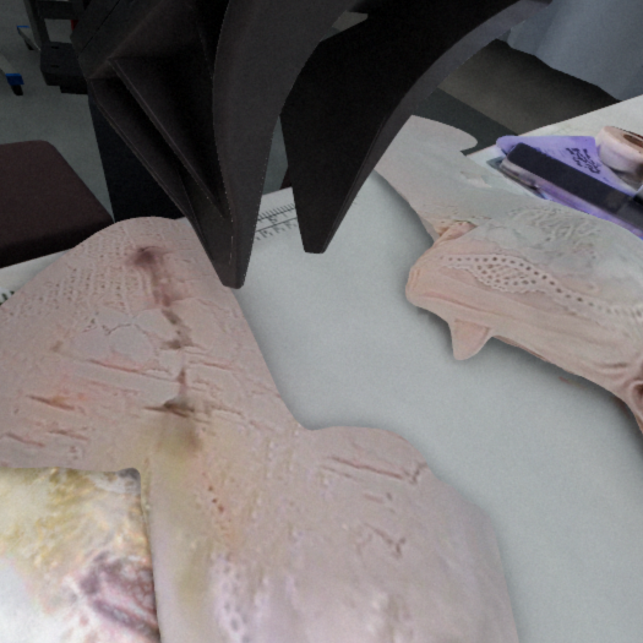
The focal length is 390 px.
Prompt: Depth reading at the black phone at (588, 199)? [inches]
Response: 14.6 inches.

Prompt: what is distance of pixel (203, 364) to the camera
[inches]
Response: 7.0 inches.

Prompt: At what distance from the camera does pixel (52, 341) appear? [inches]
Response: 6.7 inches.

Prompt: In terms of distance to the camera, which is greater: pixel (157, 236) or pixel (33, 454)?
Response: Pixel (157, 236).

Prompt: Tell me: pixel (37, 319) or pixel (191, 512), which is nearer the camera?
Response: Pixel (191, 512).

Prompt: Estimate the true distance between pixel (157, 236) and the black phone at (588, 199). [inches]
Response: 15.8 inches.

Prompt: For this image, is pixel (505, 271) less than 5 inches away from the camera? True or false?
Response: False.

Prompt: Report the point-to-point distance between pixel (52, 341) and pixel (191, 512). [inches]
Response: 3.7 inches.

